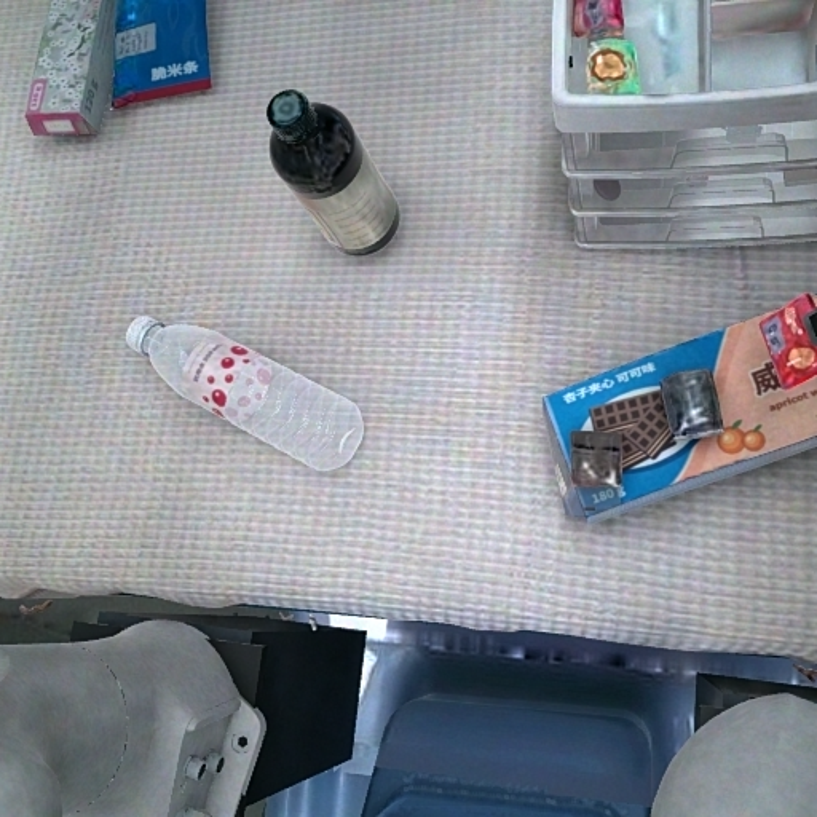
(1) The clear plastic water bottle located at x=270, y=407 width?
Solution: Approx. 5.9 centimeters
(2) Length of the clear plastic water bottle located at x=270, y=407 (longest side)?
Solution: Approx. 20.2 centimeters
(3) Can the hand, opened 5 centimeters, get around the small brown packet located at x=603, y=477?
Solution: Yep
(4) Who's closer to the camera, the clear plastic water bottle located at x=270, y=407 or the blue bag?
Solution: The clear plastic water bottle
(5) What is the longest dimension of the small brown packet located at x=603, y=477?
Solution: Approx. 6.1 centimeters
